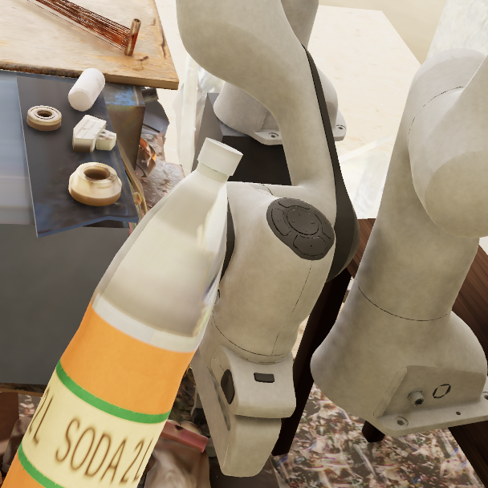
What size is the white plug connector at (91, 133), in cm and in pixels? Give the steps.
Physical size ≈ 4.6 cm
Edges: (73, 132), (116, 136)
Apparent size = √((116 − 73)² + (136 − 132)²) = 43 px
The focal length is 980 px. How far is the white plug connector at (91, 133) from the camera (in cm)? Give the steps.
Distance from the camera = focal length × physical size ÷ apparent size = 980 × 4.6 ÷ 43 = 104.8 cm
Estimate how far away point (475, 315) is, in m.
1.453
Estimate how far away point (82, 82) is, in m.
1.061
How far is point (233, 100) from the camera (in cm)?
157.5
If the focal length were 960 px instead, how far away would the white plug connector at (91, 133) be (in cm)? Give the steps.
Distance from the camera = focal length × physical size ÷ apparent size = 960 × 4.6 ÷ 43 = 102.7 cm
